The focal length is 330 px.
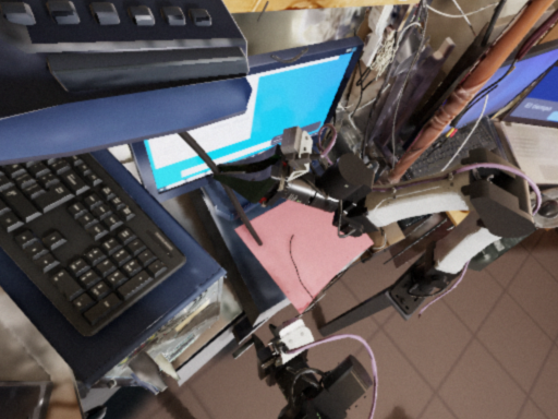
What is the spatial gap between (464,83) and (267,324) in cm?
129.0

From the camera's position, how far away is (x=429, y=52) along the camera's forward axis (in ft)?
2.57

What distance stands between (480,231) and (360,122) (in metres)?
0.67

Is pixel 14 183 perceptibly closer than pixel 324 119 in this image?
Yes

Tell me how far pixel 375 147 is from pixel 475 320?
1286mm

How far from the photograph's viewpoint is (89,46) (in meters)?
0.24

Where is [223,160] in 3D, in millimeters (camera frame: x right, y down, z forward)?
(-101, -102, 724)

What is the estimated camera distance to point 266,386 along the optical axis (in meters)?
1.45

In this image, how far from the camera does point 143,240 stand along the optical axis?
46.4 cm

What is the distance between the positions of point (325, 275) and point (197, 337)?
13.14 inches

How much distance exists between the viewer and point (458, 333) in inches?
65.16

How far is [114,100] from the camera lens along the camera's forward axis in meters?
0.28

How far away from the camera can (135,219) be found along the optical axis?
475mm

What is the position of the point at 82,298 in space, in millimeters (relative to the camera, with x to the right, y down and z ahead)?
(-209, 99, 423)

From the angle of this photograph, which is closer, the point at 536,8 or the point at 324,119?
the point at 536,8

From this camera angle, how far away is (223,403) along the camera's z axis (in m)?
1.41

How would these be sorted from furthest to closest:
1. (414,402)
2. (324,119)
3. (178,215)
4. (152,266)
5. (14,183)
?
(414,402) > (178,215) > (324,119) > (14,183) > (152,266)

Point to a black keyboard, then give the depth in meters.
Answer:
(31, 214), 0.458 meters
